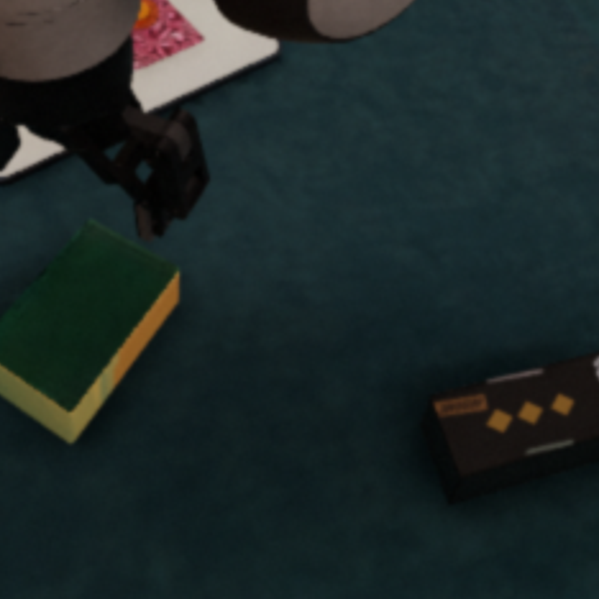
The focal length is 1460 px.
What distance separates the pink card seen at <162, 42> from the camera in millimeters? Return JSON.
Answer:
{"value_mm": 945}
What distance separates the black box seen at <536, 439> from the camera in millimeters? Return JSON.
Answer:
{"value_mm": 766}
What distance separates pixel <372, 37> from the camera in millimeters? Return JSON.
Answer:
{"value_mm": 983}
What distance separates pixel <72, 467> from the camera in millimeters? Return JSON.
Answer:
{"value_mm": 763}
